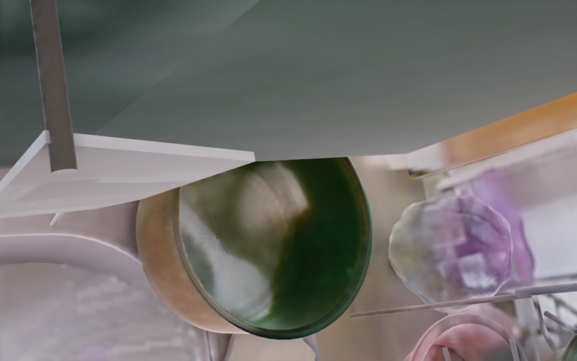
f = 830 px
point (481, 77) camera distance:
0.299 m
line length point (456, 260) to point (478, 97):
1.533 m
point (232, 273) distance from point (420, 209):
1.069 m
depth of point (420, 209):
1.928 m
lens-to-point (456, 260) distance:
1.825 m
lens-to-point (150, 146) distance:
0.144 m
